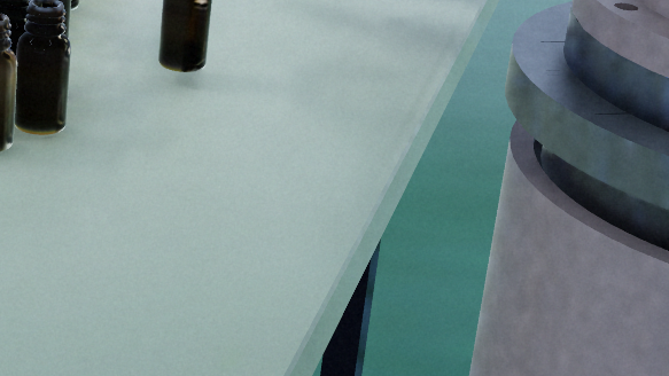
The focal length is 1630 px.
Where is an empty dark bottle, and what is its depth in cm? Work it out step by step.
Pixel: (183, 45)
Edge pixels: (161, 12), (209, 16)
Size in the image = sqrt((209 - 161)^2 + (16 - 12)^2) = 48 px
True size ≈ 2.3 cm
Distance = focal length * true size / size in the image = 1630 * 2.3 / 48 = 78.1 cm
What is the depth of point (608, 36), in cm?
44.0
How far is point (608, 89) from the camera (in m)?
0.44
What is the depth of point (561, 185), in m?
0.46
